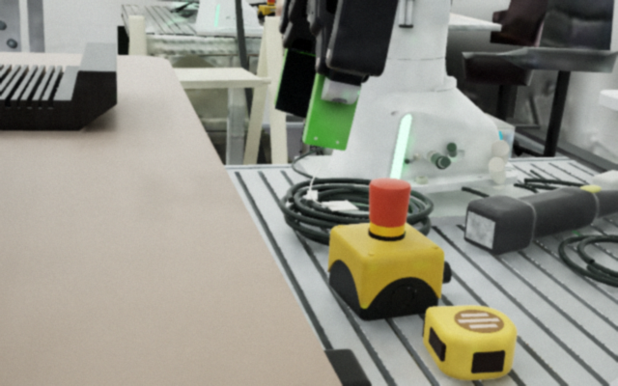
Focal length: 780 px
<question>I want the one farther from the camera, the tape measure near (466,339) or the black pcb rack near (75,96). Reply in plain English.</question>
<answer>The black pcb rack is more distant.</answer>
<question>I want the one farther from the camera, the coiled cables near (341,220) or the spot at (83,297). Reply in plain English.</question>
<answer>The coiled cables near (341,220) is more distant.</answer>
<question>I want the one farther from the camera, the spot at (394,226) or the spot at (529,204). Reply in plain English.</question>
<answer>The spot at (529,204) is more distant.</answer>
